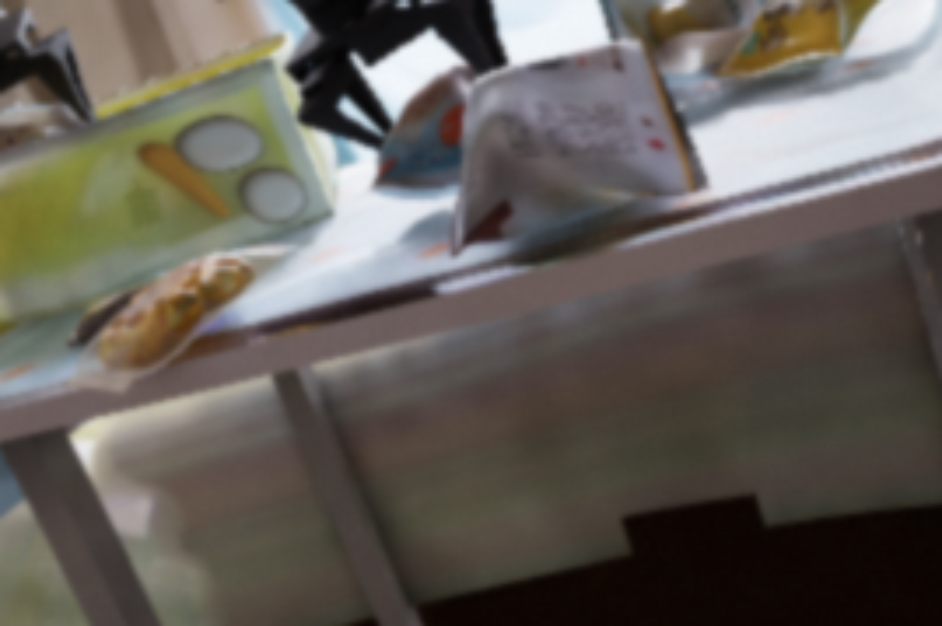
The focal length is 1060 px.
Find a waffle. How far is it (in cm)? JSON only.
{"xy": [141, 351], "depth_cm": 53.3}
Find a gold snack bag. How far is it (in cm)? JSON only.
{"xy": [779, 36], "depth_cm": 65.2}
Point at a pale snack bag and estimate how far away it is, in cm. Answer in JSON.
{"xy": [646, 15], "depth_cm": 71.5}
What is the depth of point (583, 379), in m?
0.952
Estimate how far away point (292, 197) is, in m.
0.782
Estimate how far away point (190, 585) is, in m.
1.084
